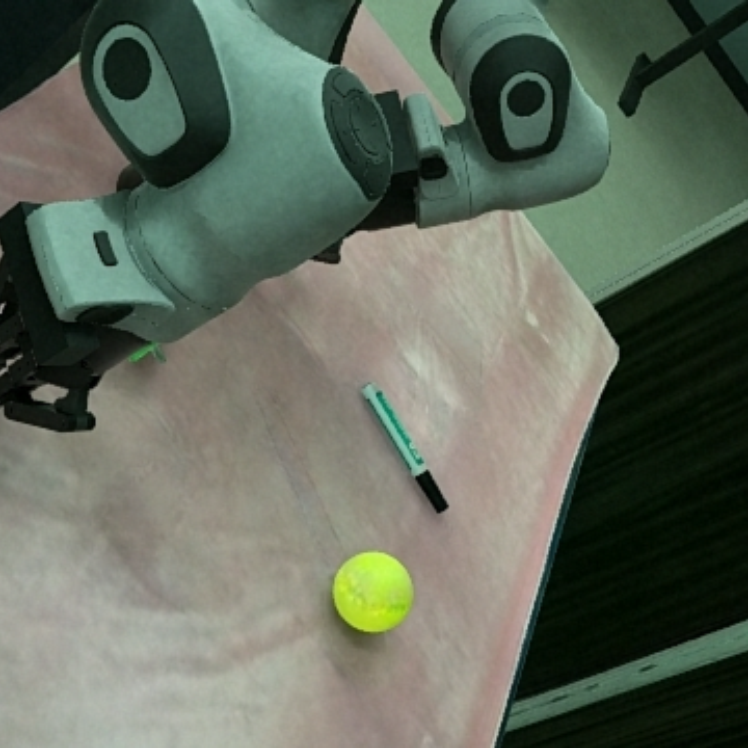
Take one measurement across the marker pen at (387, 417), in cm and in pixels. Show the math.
Physical size ≈ 10.2 cm
Opposite edges: (367, 384), (421, 473)
Apparent size = √((421 - 367)² + (473 - 384)²) = 104 px
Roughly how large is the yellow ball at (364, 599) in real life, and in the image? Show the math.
Physical size ≈ 6.6 cm
Opposite edges: (345, 620), (400, 564)
Apparent size = √((400 - 345)² + (620 - 564)²) = 78 px
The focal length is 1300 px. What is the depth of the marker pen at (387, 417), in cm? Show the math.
Depth = focal length × physical size / apparent size = 1300 × 10.2 / 104 = 127.5 cm
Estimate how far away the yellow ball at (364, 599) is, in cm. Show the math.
Depth = focal length × physical size / apparent size = 1300 × 6.6 / 78 = 110.0 cm
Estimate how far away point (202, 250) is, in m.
0.704
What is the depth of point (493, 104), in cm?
109.5
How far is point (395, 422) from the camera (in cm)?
129.3
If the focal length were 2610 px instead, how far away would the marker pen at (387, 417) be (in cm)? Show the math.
Depth = focal length × physical size / apparent size = 2610 × 10.2 / 104 = 256.0 cm
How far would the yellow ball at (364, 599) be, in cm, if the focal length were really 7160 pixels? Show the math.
Depth = focal length × physical size / apparent size = 7160 × 6.6 / 78 = 605.8 cm
